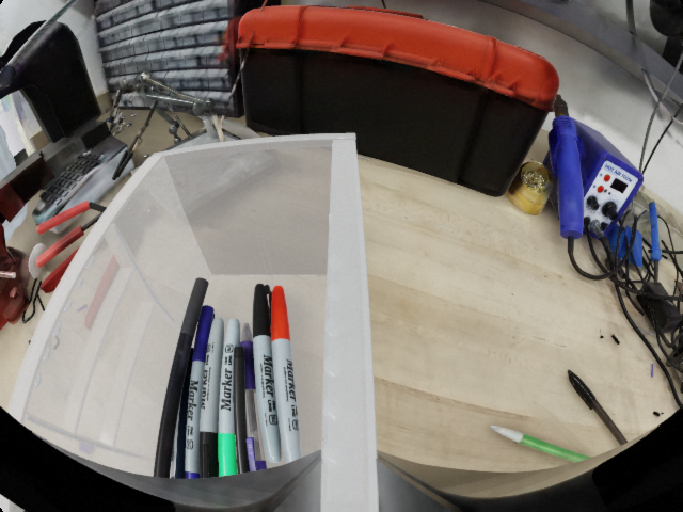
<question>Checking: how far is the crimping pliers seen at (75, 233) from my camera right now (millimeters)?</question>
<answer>Around 235 millimeters</answer>
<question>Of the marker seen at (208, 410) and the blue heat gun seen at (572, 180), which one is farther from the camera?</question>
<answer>The blue heat gun</answer>
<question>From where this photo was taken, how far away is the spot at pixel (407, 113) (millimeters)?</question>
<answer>Around 345 millimeters</answer>
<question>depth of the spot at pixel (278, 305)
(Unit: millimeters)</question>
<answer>Around 210 millimeters</answer>
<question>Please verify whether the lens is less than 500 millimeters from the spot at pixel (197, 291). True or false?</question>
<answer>True</answer>
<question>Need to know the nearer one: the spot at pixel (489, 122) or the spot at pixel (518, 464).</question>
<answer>The spot at pixel (518, 464)</answer>
